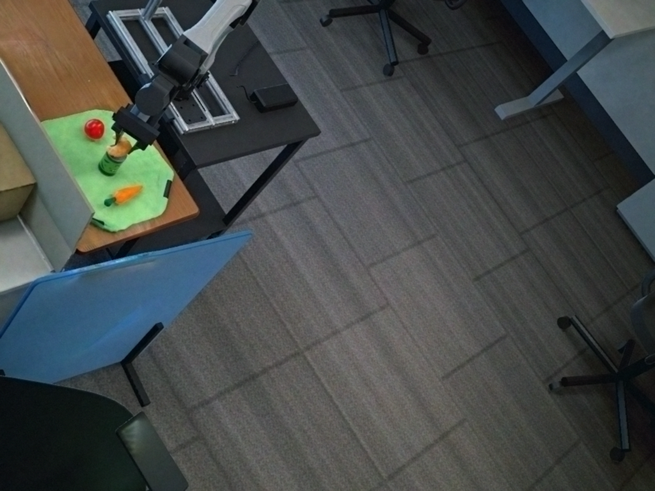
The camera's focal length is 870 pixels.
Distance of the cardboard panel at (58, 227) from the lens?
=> 1.79m.
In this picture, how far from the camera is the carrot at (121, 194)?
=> Around 1.89m.
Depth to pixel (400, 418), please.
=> Somewhere near 3.00m.
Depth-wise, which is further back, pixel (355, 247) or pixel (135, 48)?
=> Pixel (355, 247) is more distant.
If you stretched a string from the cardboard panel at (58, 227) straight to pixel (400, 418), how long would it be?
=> About 1.58m.
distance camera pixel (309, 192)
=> Looks like 3.34m.
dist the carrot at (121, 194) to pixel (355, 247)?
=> Just about 1.55m.
